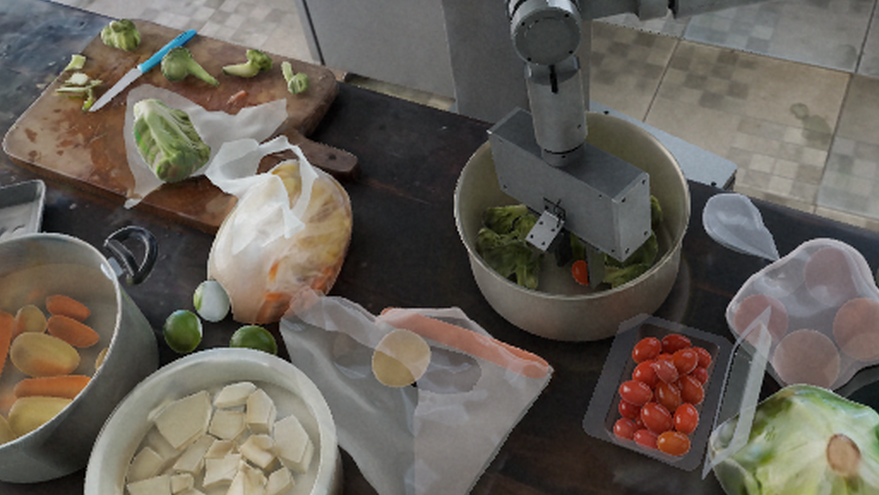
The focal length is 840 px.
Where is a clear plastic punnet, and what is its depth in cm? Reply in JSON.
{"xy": [739, 399], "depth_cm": 79.9}
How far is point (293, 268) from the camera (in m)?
0.931
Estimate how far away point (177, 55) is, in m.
1.115
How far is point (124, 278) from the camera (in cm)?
100.4
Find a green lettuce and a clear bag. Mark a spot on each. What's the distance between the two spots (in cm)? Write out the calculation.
Green lettuce: pixel (828, 490), depth ~ 69.4 cm
Clear bag: pixel (408, 451), depth ~ 80.5 cm
Difference across the image ~ 35.3 cm
Depth difference = 80.5 - 69.4 = 11.1 cm
Straight-line distance = sqrt(difference across the image**2 + depth difference**2) = sqrt(35.3**2 + 11.1**2) = 37.0 cm
